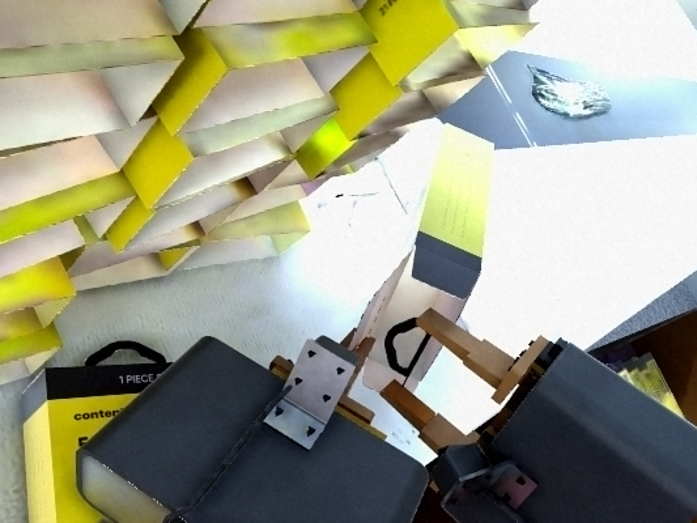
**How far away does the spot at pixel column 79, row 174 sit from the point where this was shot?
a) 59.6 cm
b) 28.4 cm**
b

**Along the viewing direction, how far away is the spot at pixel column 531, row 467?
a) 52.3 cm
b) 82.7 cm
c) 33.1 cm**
c

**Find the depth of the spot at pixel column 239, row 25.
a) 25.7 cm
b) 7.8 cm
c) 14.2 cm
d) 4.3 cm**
a

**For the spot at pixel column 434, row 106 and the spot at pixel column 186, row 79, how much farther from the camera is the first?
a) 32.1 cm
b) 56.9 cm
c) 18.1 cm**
c

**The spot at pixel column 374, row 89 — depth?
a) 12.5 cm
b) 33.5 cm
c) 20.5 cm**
b

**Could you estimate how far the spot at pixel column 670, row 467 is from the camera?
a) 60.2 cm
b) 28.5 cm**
b

